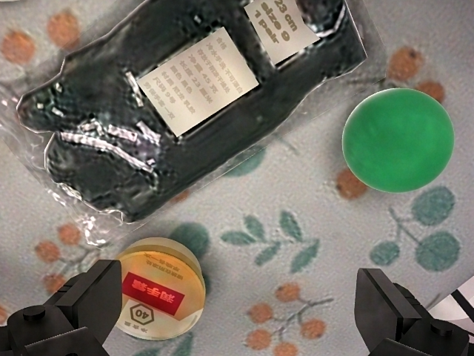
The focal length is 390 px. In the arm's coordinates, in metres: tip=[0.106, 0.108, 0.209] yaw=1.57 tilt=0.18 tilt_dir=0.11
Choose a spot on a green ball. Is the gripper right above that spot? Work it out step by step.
Green ball: pixel (408, 128)
Spot straight below the gripper: (239, 168)
Error right in the image ≈ 0.087 m
Error up in the image ≈ 0.044 m
Image right, in the arm's axes = (cos(yaw), sin(yaw)) = (cos(1.57), sin(1.57)) = (0.001, 1.000)
Image up, in the arm's axes = (-sin(yaw), cos(yaw)) = (-1.000, 0.001)
Move = error right · image right + error up · image up = 0.087 · (0.001, 1.000) + 0.044 · (-1.000, 0.001) = (-0.044, 0.087) m
Target = tip + move = (0.106, 0.108) + (-0.044, 0.087) = (0.062, 0.195) m
Length of the move = √((-0.044)² + 0.087²) = 0.097 m
Lined up (within 0.02 m)? 0.097 ≥ 0.02, so no
